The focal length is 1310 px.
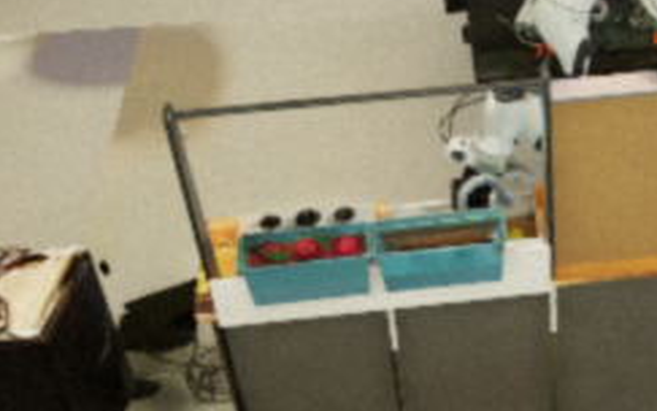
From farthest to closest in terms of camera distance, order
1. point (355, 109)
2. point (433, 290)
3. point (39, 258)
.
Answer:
point (355, 109)
point (39, 258)
point (433, 290)

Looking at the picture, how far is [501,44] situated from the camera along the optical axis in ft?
9.737

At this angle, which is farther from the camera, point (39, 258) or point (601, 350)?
point (39, 258)

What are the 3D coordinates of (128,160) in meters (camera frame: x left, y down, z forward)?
(0.593, -0.135, 3.997)

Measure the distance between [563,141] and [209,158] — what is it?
1.713 m

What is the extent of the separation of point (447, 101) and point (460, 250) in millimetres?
1538

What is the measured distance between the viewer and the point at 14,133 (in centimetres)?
416.1

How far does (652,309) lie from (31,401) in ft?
4.511

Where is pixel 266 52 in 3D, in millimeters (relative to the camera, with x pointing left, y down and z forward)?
(202, -499, 4310)

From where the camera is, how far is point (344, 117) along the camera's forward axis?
401.7 centimetres

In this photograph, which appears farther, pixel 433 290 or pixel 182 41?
pixel 182 41

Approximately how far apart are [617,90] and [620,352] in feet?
2.366

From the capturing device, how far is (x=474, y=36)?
118.21 inches

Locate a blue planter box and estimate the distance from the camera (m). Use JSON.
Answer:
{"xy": [431, 263], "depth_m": 2.560}

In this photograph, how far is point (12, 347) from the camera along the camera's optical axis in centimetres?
282.5

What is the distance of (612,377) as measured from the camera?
286.6 cm

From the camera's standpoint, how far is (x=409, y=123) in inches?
155.88

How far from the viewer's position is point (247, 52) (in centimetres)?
432.2
